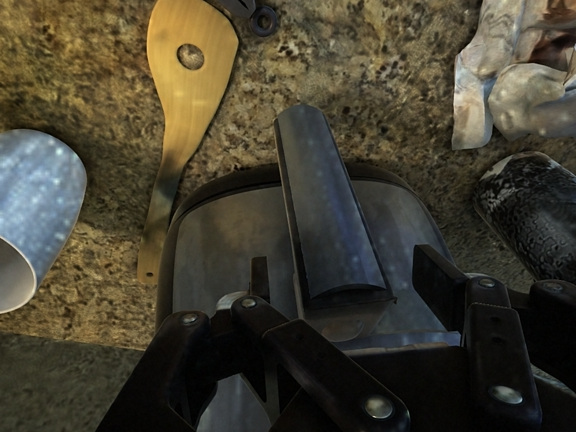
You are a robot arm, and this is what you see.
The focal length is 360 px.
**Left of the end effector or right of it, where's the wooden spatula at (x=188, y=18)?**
Left.

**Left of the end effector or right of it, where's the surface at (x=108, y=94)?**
Left.

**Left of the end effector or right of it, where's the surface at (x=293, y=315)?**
Left.

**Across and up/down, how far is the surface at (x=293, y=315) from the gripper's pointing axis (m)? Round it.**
0.02 metres to the left; 0.04 metres down.

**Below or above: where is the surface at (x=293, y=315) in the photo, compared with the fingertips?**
Below.

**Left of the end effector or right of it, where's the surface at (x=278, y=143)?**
Left.

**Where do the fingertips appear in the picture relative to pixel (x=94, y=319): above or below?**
Above.

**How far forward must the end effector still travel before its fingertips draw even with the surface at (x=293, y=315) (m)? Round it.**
Around 0.02 metres.

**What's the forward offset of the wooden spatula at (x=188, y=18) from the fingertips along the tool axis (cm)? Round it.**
Around 14 centimetres.

